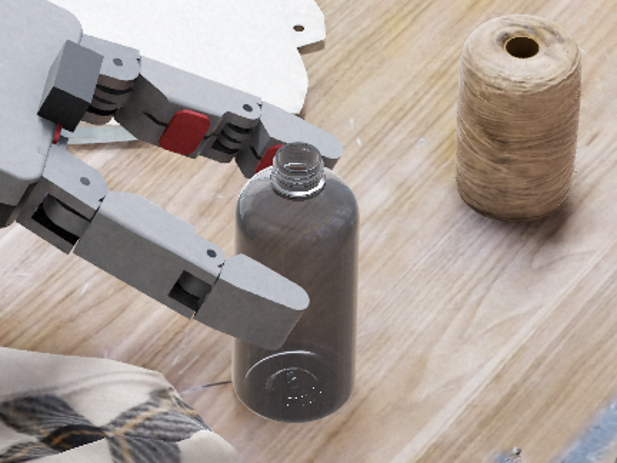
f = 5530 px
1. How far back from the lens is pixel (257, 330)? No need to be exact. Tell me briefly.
Maybe 2.9m.
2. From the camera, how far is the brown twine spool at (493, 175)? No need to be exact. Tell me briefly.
Close to 3.1m.
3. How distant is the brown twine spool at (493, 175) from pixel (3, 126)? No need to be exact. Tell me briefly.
Somewhere around 0.3m.
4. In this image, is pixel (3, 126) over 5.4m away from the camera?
no
